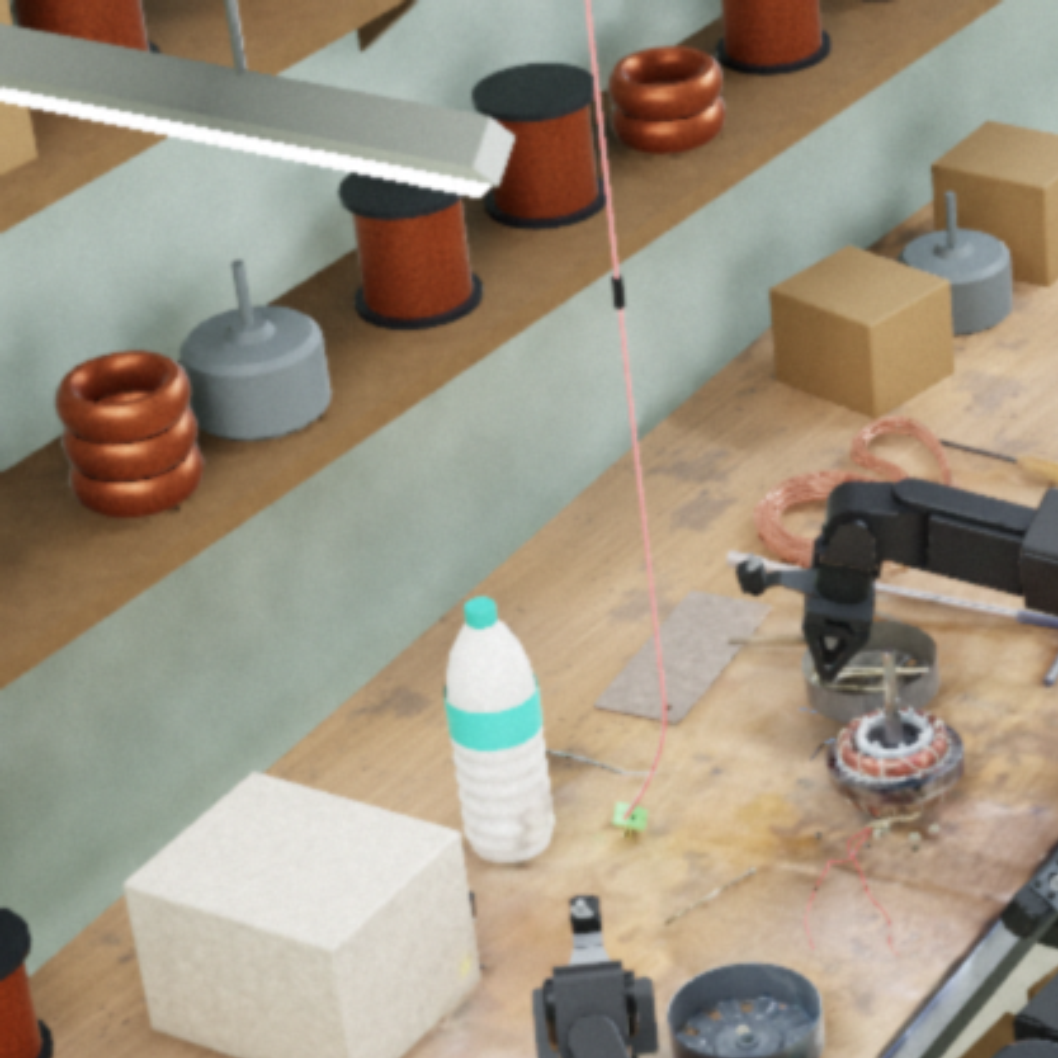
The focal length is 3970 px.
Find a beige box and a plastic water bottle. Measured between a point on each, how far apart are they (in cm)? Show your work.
Beige box: at (295, 978), depth ≈ 354.3 cm
Plastic water bottle: at (478, 688), depth ≈ 377.4 cm
Gap across the image ≈ 29.1 cm
Depth gap = 377.4 - 354.3 = 23.1 cm
Total distance = sqrt(gap across the image^2 + depth gap^2) = sqrt(29.1^2 + 23.1^2) = 37.2 cm
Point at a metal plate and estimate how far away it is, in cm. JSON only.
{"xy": [693, 640], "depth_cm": 419.8}
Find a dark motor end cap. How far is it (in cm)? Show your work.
Pixel: (797, 1033)
Opposite edges: (670, 1037), (823, 1020)
Size in the image = sqrt((823 - 670)^2 + (1037 - 1020)^2) = 154 px
True size ≈ 13.8 cm
Distance from the camera = focal length * true size / size in the image = 3970 * 13.8 / 154 = 355.8 cm
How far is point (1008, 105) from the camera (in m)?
5.152
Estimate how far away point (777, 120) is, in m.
4.307
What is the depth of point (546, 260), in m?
4.059
